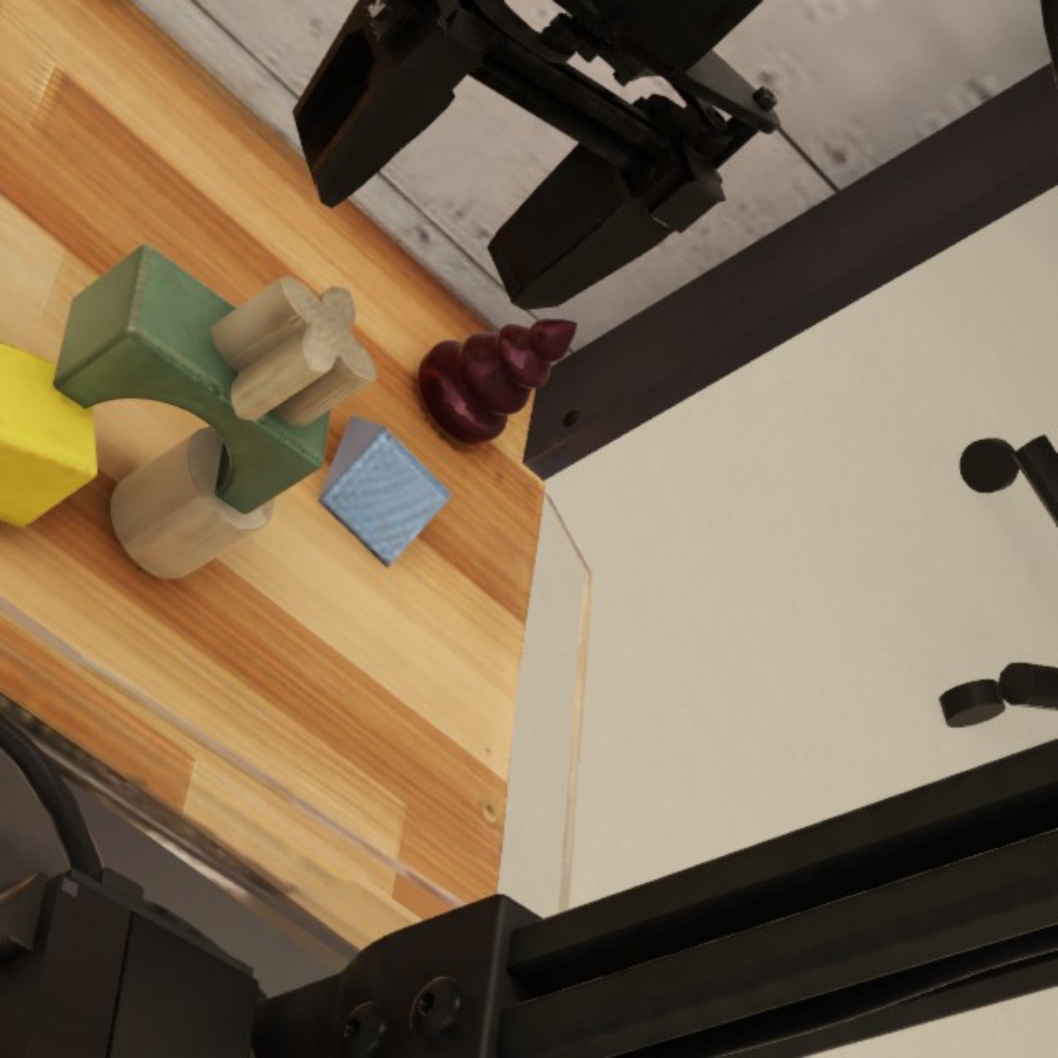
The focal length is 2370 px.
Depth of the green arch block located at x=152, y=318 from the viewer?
21.3 inches
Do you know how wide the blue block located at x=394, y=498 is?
1.3 inches
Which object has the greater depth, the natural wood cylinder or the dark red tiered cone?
The dark red tiered cone
